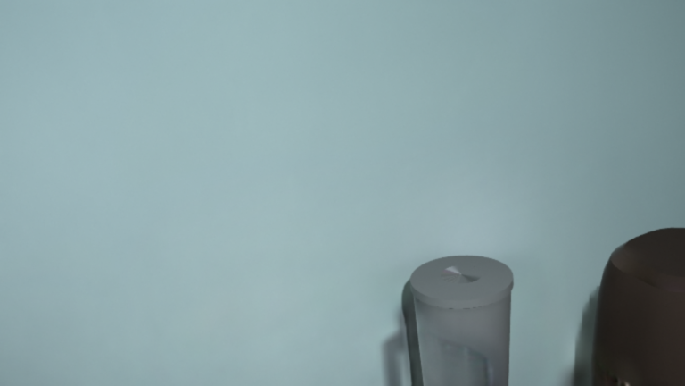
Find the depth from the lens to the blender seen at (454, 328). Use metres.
3.56

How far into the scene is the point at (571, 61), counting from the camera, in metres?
3.76

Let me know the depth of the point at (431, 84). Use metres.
3.61

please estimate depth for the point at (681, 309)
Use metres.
3.45

